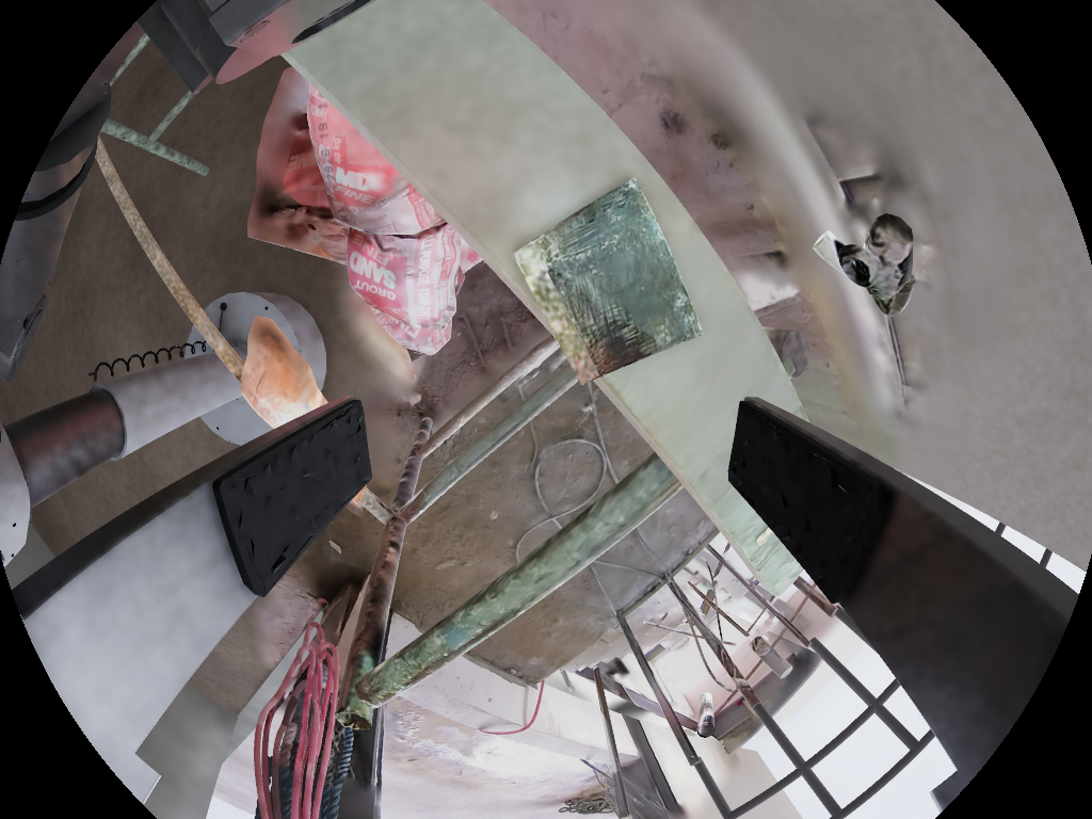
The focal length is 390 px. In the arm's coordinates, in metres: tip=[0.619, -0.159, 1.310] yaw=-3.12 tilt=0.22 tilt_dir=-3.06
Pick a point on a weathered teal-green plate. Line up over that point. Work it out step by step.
Weathered teal-green plate: at (639, 305)
Where the gripper would land: (472, 318)
Gap right in the image ≈ 0.079 m
Gap up in the image ≈ 0.034 m
Image right, in the arm's axes = (cos(yaw), sin(yaw)) = (cos(-3.12), sin(-3.12)) = (-1.000, -0.022)
Image up, in the arm's axes = (-sin(yaw), cos(yaw)) = (0.022, -1.000)
Move = gap right × image right + gap up × image up = 0.079 × (-1.000, -0.022) + 0.034 × (0.022, -1.000) = (-0.078, -0.036) m
Target = tip + move = (0.619, -0.159) + (-0.078, -0.036) = (0.541, -0.195) m
Length of the move = √((-0.078)² + (-0.036)²) = 0.086 m
Lined up before the move (within 0.02 m)? 0.086 ≥ 0.02, so no
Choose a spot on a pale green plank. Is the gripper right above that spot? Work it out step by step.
Pale green plank: at (495, 92)
Where the gripper would land: (472, 318)
Gap right in the image ≈ -0.004 m
Gap up in the image ≈ 0.163 m
Image right, in the arm's axes = (cos(yaw), sin(yaw)) = (cos(-3.12), sin(-3.12)) = (-1.000, -0.022)
Image up, in the arm's axes = (-sin(yaw), cos(yaw)) = (0.022, -1.000)
Move = gap right × image right + gap up × image up = -0.004 × (-1.000, -0.022) + 0.163 × (0.022, -1.000) = (0.008, -0.163) m
Target = tip + move = (0.619, -0.159) + (0.008, -0.163) = (0.627, -0.322) m
Length of the move = √(0.008² + (-0.163)²) = 0.163 m
Lined up (within 0.02 m)? 0.163 ≥ 0.02, so no
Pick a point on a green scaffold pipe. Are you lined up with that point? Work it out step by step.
Green scaffold pipe: at (501, 599)
Where the gripper would land: (472, 318)
Gap right in the image ≈ -0.006 m (as if seen from straight overhead; perspective puts the point's pixel right of the landing spot)
Gap up in the image ≈ -0.211 m
Image right, in the arm's axes = (cos(yaw), sin(yaw)) = (cos(-3.12), sin(-3.12)) = (-1.000, -0.022)
Image up, in the arm's axes = (-sin(yaw), cos(yaw)) = (0.022, -1.000)
Move = gap right × image right + gap up × image up = -0.006 × (-1.000, -0.022) + (-0.211) × (0.022, -1.000) = (0.001, 0.211) m
Target = tip + move = (0.619, -0.159) + (0.001, 0.211) = (0.620, 0.052) m
Length of the move = √(0.001² + 0.211²) = 0.211 m
Lined up (within 0.02 m)? 0.211 ≥ 0.02, so no
